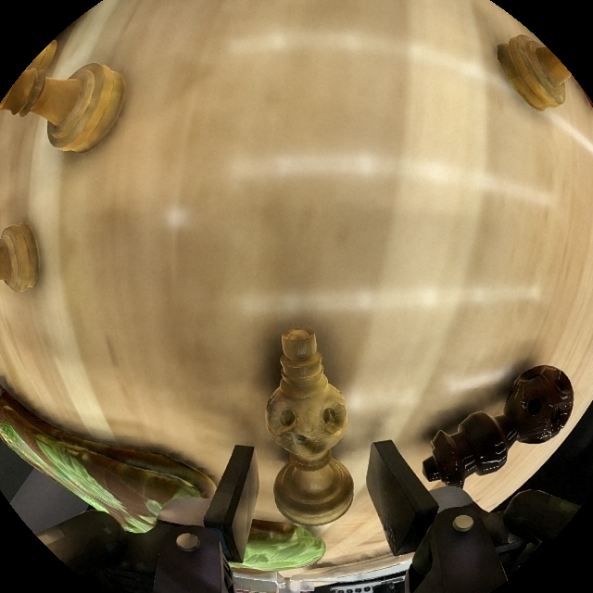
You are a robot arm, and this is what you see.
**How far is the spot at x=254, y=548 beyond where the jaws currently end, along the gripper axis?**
around 2.2 cm

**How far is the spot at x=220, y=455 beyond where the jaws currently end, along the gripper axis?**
around 1.2 cm

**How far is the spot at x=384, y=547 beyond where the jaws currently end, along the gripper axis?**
around 9.5 cm

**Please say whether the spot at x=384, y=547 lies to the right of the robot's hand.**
yes

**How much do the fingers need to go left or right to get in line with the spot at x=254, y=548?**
left: 3.3 cm

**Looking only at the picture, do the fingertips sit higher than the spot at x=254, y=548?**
yes

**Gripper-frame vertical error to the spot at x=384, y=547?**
down: 22.9 cm

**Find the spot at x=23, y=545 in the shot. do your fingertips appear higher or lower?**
higher

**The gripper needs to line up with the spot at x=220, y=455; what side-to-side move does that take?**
left: 3.9 cm

